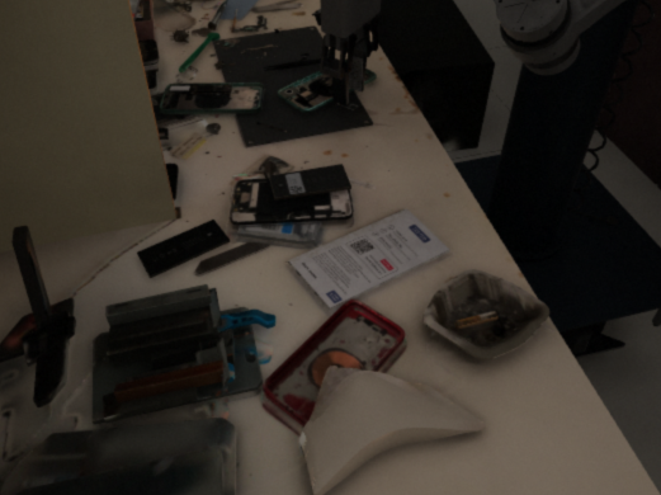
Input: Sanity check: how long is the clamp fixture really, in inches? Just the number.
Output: 6.5
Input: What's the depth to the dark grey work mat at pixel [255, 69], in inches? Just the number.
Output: 41.2
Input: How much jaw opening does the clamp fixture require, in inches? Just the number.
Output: 4.4
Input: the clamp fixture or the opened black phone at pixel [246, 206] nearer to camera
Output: clamp fixture
